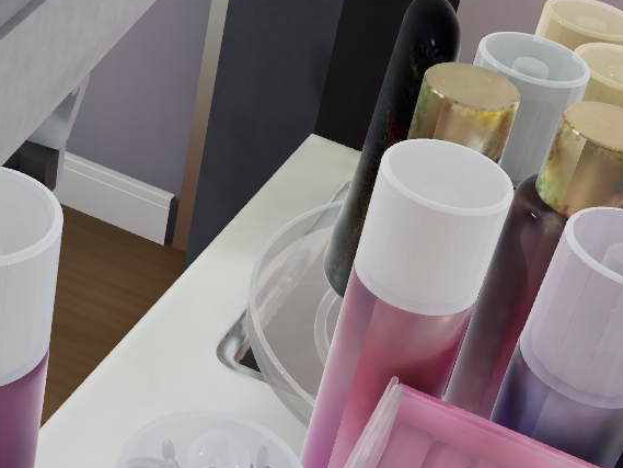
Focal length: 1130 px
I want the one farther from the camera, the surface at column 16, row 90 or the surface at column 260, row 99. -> surface at column 260, row 99
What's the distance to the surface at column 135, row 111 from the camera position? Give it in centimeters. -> 182.4
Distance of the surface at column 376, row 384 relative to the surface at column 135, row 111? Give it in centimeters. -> 144.9
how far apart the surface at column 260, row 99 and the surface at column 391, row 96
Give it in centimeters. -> 45.8
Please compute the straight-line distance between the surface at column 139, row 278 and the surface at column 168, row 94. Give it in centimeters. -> 30.1
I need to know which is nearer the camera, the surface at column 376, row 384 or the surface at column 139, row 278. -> surface at column 376, row 384
